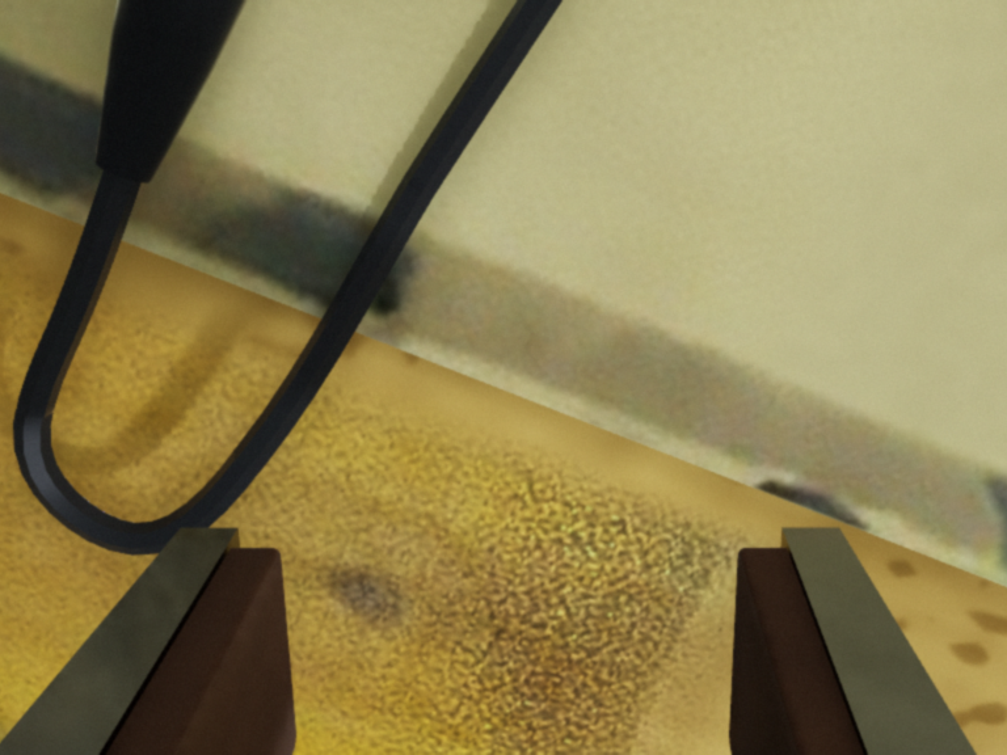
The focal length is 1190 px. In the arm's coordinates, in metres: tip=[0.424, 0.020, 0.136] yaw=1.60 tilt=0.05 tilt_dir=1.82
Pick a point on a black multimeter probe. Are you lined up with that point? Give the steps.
Black multimeter probe: pixel (148, 121)
Where the gripper would land: (512, 364)
Gap right in the picture ~ -0.031 m
Gap up in the picture ~ 0.031 m
Picture right, in the arm's axes = (cos(yaw), sin(yaw)) = (cos(1.60), sin(1.60)) = (-0.029, 1.000)
Picture up, in the arm's axes = (-sin(yaw), cos(yaw)) = (-1.000, -0.029)
Move = gap right * picture right + gap up * picture up = -0.031 * (-0.029, 1.000) + 0.031 * (-1.000, -0.029) = (-0.030, -0.032) m
Goal = tip + move = (0.424, 0.020) + (-0.030, -0.032) = (0.394, -0.012) m
Distance to move = sqrt((-0.030)**2 + (-0.032)**2) = 0.044 m
Lined up (within 0.02 m)? 0.044 >= 0.02, so no
